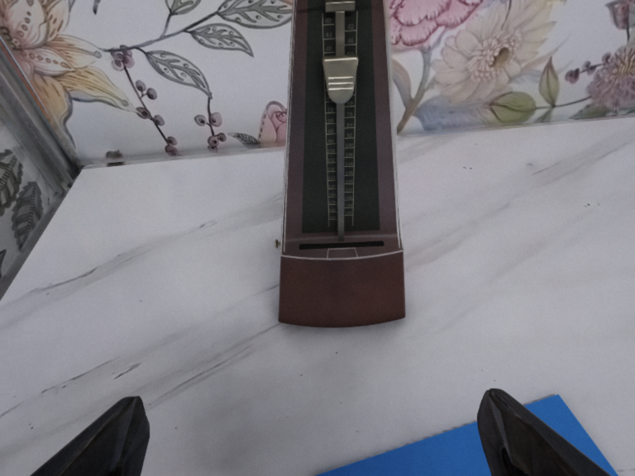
Q1. Which is further off, point (228, 201) or the brown metronome near (360, 216)? Answer in JSON.
A1. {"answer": "point (228, 201)"}

Q2. Need depth of point (448, 272) from the camera. [meters] Answer in JSON.
A2. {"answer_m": 0.283}

Q3. Compute the depth of point (629, 124) in camera coordinates. [meters] Answer in JSON.
A3. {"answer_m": 0.427}

